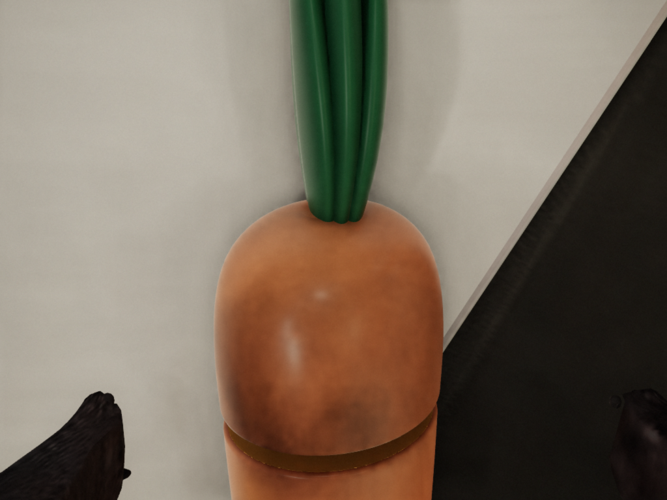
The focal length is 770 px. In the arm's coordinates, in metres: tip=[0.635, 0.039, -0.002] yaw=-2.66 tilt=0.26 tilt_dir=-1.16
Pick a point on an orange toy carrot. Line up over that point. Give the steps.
Orange toy carrot: at (292, 372)
Where the gripper would land: (364, 365)
Offset right in the picture ≈ -0.011 m
Offset up in the picture ≈ -0.001 m
Picture right, in the arm's axes = (cos(yaw), sin(yaw)) = (cos(-2.66), sin(-2.66)) = (-0.886, -0.463)
Picture up, in the arm's axes = (-sin(yaw), cos(yaw)) = (0.463, -0.886)
Move = offset right × picture right + offset up × picture up = -0.011 × (-0.886, -0.463) + (-0.001) × (0.463, -0.886) = (0.009, 0.006) m
New position = tip + move = (0.635, 0.039) + (0.009, 0.006) = (0.644, 0.045) m
Distance to move = √(0.009² + 0.006²) = 0.011 m
Already lined up (within 0.02 m)? 0.011 < 0.02, so yes
